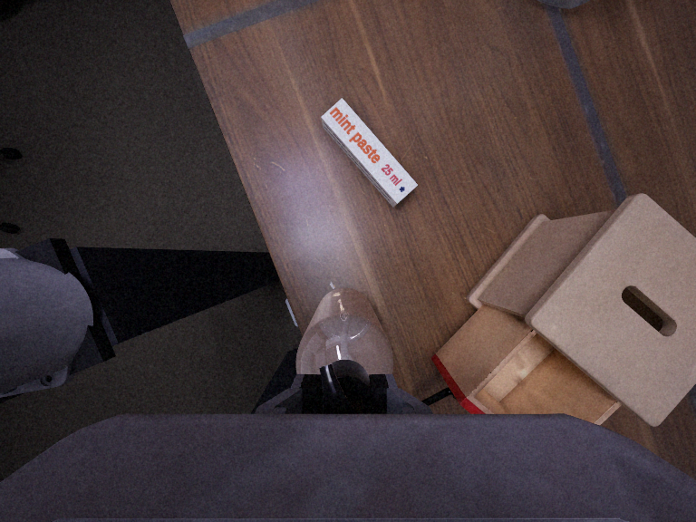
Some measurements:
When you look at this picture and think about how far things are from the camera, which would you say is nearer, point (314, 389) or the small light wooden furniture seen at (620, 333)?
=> Point (314, 389).
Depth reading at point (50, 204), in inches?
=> 45.6 in.
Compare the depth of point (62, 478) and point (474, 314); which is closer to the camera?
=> Point (62, 478).
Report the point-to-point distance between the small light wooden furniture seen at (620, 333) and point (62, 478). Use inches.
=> 13.6 in.
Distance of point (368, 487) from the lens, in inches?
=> 2.5 in.
